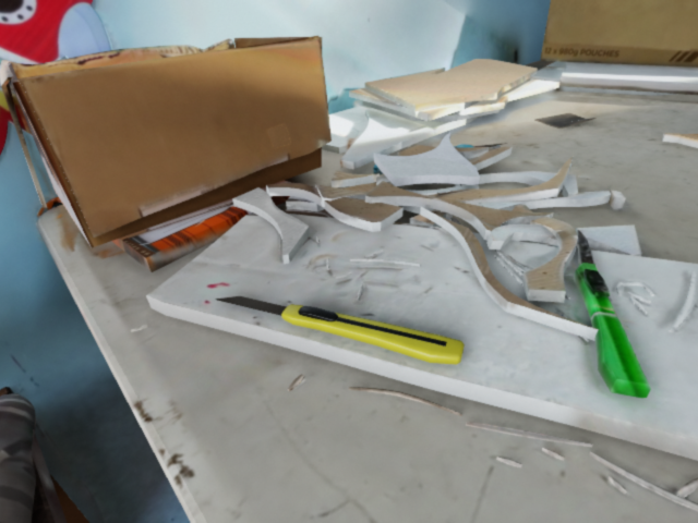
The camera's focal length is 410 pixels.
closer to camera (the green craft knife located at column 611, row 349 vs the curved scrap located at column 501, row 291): green craft knife
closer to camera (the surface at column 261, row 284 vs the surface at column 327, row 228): surface at column 261, row 284
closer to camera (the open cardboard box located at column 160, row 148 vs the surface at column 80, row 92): surface at column 80, row 92
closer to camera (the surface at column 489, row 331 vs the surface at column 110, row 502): surface at column 489, row 331
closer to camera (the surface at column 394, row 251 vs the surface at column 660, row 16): surface at column 394, row 251
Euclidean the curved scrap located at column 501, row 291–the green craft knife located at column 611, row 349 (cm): 7.3
